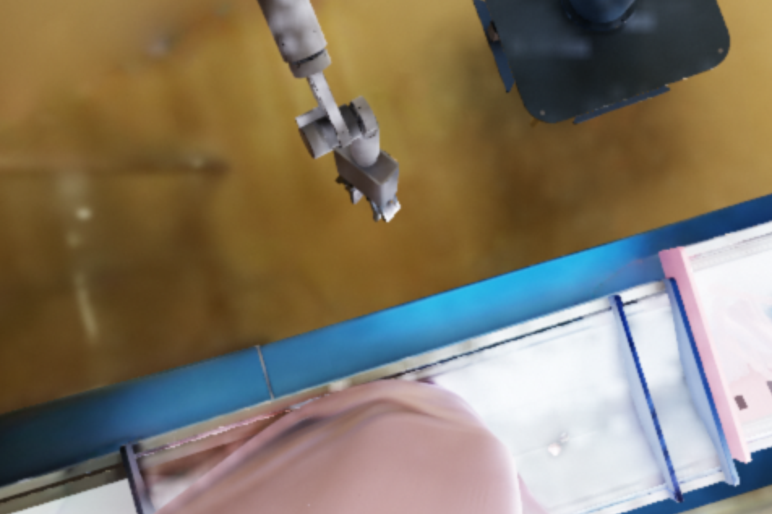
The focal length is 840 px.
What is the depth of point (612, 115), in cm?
226.8
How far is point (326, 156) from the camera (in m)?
2.251
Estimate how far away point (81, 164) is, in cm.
224.2
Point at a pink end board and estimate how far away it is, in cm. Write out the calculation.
Pixel: (688, 286)
Opposite edges: (670, 249), (741, 460)
Span in the image = sqrt((741 - 670)^2 + (460 - 249)^2) = 223 px
True span: about 38.3 cm
Distance = focal length * true span / span in the image = 840 * 38.3 / 223 = 144.3 cm
